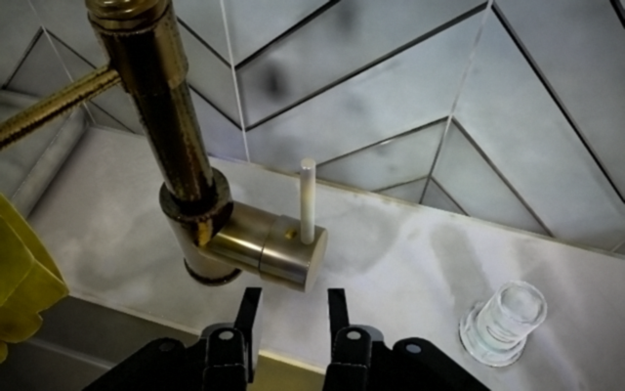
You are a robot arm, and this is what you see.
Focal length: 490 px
Of the surface at <36, 212> and the faucet located at <153, 68>, the one closer to the gripper's fingertips is the faucet located at <153, 68>.
Straight-line range from the fingertips to the surface at <259, 270>: 10.7 cm.
The surface at <526, 379> is located 20.9 cm from the end effector's fingertips.
